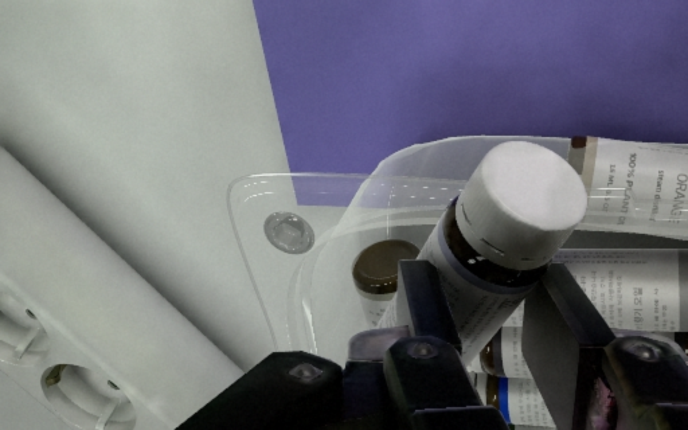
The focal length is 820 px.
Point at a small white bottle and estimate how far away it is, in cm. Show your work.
Position in the image: (479, 233)
Endpoints: (444, 211), (538, 280)
Size in the image = √((538 - 444)² + (280 - 211)²) = 117 px
Real size ≈ 2.3 cm
Distance from the camera = focal length × real size / size in the image = 820 × 2.3 / 117 = 16.1 cm
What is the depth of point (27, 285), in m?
0.28
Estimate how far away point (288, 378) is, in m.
0.12
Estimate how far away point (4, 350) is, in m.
0.31
